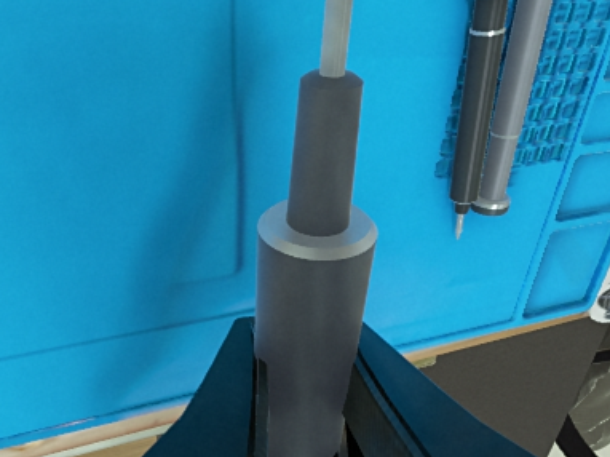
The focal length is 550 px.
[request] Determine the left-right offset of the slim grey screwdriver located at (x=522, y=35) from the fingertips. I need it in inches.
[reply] 3.3 in to the right, more or less.
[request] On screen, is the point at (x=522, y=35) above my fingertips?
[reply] Yes.
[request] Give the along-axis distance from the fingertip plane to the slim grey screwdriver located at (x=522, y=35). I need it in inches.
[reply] Estimated 4.9 in.
